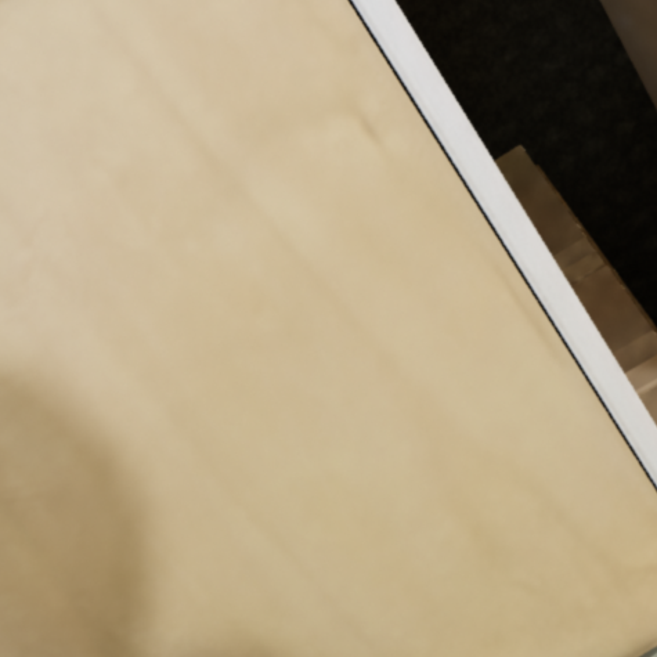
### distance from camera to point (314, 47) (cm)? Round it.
27cm

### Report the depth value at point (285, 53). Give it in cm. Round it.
27cm

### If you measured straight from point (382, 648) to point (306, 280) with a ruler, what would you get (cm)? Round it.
11cm

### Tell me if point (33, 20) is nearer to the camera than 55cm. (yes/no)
Yes

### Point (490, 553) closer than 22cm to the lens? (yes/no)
No

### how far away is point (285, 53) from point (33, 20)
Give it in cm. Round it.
6cm

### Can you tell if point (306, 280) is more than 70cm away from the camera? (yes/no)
No

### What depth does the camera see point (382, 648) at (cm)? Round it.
33cm

